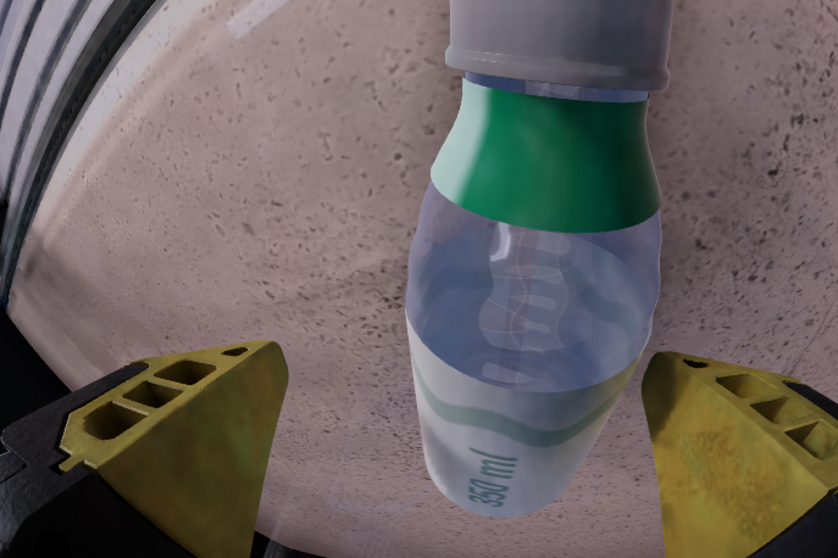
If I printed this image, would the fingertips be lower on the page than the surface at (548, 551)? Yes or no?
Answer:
No.
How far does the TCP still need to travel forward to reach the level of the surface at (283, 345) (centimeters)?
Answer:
5.2
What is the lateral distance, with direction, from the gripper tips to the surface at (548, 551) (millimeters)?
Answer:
right 96
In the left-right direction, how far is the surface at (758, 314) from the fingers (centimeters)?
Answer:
right 11.4
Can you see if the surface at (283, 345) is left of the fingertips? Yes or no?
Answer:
Yes.
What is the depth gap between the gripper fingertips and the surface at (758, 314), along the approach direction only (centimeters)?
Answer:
2.9
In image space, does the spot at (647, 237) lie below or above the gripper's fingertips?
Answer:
Above.
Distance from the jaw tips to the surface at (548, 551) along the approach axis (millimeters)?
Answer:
70
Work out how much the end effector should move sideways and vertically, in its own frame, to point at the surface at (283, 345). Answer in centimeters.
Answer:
left 8.2; down 4.5
